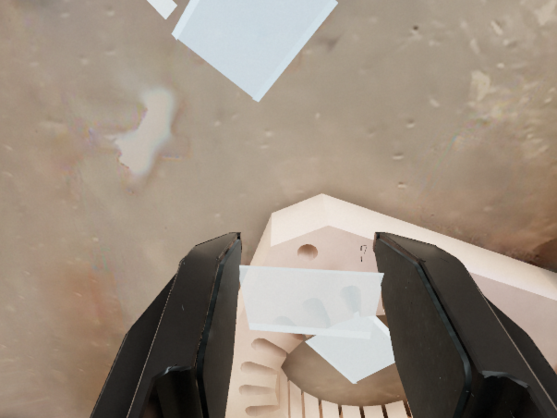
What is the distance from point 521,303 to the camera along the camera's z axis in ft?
0.460

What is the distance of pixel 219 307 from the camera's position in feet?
0.232

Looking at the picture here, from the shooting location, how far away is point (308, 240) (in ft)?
0.421

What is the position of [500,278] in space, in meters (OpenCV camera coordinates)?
(0.073, 0.024, 0.138)

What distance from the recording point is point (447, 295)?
6.7 cm

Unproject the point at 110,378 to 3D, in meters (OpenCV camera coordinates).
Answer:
(-0.026, 0.026, 0.060)

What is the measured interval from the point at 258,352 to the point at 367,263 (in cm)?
5.6

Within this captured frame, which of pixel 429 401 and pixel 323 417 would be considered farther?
pixel 323 417

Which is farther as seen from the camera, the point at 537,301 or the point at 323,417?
the point at 323,417

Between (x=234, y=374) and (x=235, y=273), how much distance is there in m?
0.084

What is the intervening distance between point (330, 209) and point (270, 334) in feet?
0.171

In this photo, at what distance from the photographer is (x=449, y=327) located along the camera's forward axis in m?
0.062

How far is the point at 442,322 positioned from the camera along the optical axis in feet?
0.208

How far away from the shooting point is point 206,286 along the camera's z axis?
69 mm

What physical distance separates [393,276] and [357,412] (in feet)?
0.458

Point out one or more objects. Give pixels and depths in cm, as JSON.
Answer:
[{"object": "insulator sheet", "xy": [321, 289], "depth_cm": 10.4}]

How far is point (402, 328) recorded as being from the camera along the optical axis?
0.274ft

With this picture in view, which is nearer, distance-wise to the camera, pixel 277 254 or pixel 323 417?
pixel 277 254
